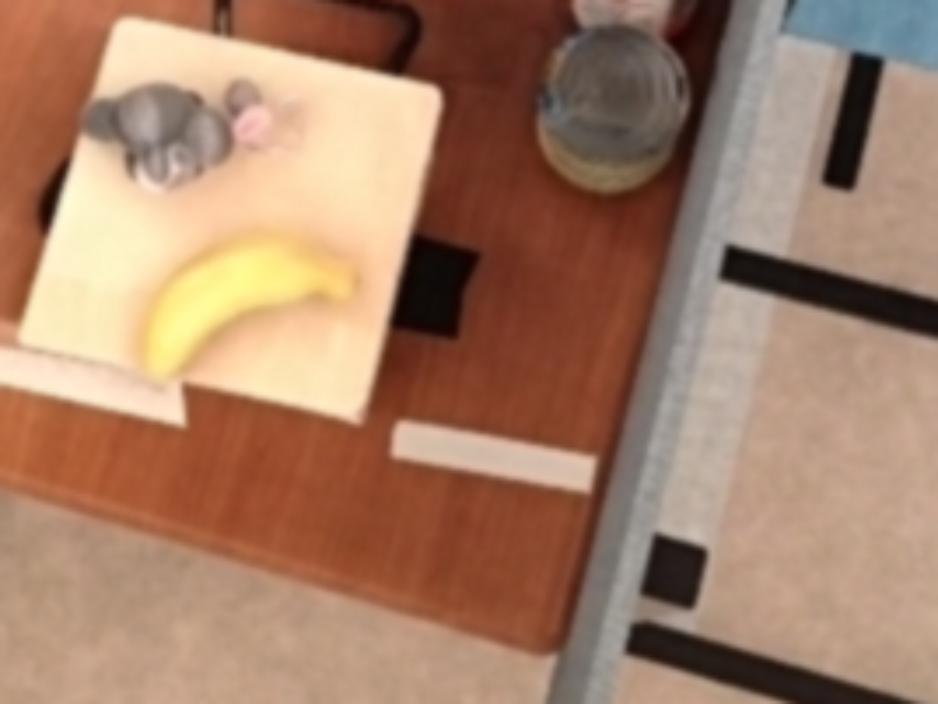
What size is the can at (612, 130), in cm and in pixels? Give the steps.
Actual size ≈ 7.9 cm
Edge pixels: (612, 24), (612, 191)
Size in pixels = 191 − 24 = 167 px
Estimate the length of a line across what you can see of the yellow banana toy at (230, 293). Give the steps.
Actual size ≈ 8.1 cm
Edge pixels: (144, 331), (324, 253)
Size in pixels = √((324 − 144)² + (331 − 253)²) = 196 px
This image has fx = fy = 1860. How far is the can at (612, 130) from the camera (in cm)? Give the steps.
Depth = focal length × actual size ÷ size in pixels = 1860 × 7.9 ÷ 167 = 88.0 cm
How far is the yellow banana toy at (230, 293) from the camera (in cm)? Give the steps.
Depth = focal length × actual size ÷ size in pixels = 1860 × 8.1 ÷ 196 = 76.9 cm
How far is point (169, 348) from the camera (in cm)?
75.9
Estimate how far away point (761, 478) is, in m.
1.480
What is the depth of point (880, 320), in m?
1.487
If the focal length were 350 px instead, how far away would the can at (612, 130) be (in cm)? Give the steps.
Depth = focal length × actual size ÷ size in pixels = 350 × 7.9 ÷ 167 = 16.6 cm
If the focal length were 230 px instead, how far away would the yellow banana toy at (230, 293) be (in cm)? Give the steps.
Depth = focal length × actual size ÷ size in pixels = 230 × 8.1 ÷ 196 = 9.5 cm
